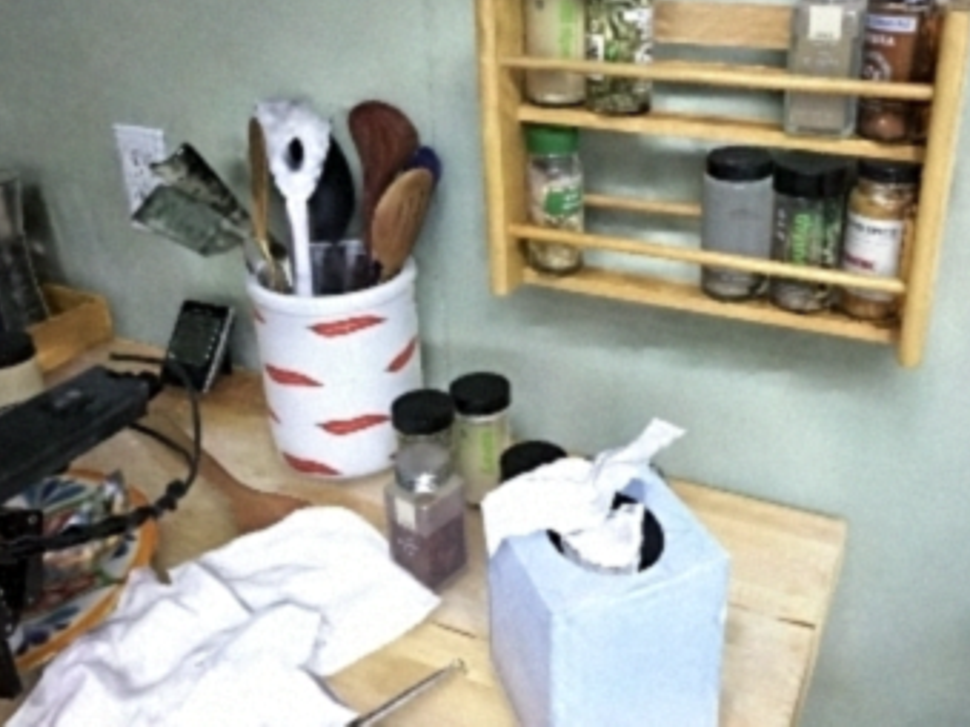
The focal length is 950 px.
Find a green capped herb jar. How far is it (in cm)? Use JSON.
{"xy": [562, 178], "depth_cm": 70.8}
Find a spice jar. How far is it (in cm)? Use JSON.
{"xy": [814, 230], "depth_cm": 64.9}
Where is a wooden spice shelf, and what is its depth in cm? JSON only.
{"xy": [499, 135], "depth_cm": 68.4}
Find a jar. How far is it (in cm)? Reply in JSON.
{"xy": [616, 4], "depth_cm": 63.8}
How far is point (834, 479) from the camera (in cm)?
78.9
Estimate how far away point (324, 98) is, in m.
0.855
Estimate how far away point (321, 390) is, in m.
0.791
